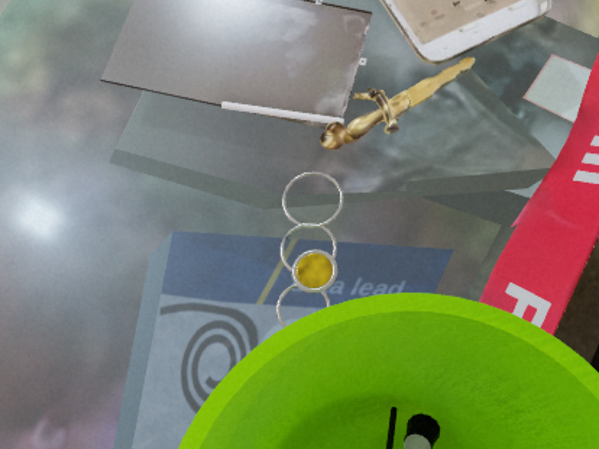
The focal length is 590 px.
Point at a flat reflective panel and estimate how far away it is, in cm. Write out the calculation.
Location: (232, 55)
Opposite edges: (124, 23), (357, 70)
Apparent size = √((357 - 124)² + (70 - 23)²) = 238 px
Physical size ≈ 12.8 cm
Distance = focal length × physical size / apparent size = 590 × 12.8 / 238 = 31.7 cm
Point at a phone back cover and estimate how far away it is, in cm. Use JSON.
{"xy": [413, 3], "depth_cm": 31.6}
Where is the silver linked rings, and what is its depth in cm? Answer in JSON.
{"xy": [307, 270], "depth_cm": 27.3}
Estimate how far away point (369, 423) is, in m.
0.254
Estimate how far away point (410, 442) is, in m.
0.233
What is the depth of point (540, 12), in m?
0.313
